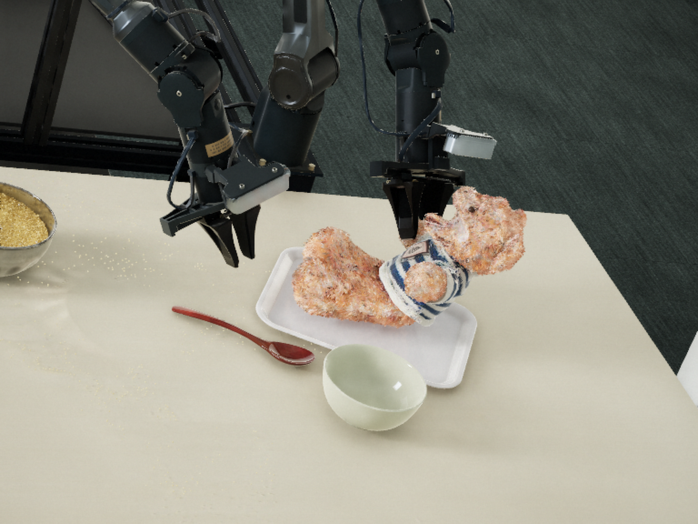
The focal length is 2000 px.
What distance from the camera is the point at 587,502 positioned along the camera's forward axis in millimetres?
2277

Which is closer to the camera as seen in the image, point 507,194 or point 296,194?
point 296,194

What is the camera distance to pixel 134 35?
7.295 feet

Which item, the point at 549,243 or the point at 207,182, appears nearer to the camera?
the point at 207,182

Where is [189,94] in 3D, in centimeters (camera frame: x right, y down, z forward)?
(-17.8, -18.7, 223.0)

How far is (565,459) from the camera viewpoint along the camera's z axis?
91.91 inches

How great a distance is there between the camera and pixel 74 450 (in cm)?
208.8

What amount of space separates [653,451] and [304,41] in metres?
0.68

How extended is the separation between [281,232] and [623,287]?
1824 millimetres

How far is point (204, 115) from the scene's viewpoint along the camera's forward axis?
2251mm

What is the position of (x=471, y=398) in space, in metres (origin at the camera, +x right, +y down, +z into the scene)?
(0.146, 0.163, 2.382)

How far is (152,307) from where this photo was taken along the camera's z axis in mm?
2345

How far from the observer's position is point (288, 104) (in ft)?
8.45

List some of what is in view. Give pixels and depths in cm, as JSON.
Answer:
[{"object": "orange-pink teddy bear", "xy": [324, 271], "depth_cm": 238.0}, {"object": "pale green bowl", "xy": [362, 381], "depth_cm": 231.6}, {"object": "dark red spoon", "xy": [276, 350], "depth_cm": 233.4}]

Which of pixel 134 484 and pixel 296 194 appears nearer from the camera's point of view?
pixel 134 484

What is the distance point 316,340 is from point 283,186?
0.21 m

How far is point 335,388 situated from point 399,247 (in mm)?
440

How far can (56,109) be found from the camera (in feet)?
8.77
